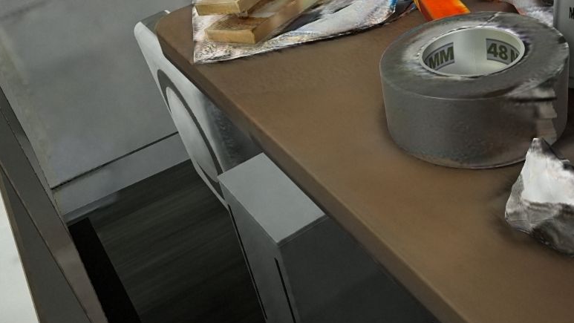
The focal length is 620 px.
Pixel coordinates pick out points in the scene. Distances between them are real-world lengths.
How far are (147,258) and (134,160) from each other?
0.388 meters

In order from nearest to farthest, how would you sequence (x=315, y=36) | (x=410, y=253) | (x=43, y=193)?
1. (x=410, y=253)
2. (x=315, y=36)
3. (x=43, y=193)

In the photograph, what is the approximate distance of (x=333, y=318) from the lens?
3.379ft

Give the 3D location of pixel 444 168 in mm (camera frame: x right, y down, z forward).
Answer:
(94, 4, 369)

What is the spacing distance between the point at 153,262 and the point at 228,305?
26.0 centimetres

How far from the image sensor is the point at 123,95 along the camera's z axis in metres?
1.734

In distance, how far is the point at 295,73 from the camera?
50.3 cm

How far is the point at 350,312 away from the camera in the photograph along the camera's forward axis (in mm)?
1049

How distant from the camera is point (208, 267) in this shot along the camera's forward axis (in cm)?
146.6

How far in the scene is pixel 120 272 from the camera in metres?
1.516

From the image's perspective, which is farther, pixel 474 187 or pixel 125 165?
pixel 125 165

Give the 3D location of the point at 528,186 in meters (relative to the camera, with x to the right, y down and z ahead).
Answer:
(0.118, 0.012, 0.301)

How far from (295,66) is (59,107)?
4.290 feet

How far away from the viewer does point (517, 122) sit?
34.3 centimetres

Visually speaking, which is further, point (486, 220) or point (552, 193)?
point (486, 220)

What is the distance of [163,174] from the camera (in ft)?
5.937

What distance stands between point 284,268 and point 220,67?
453 mm
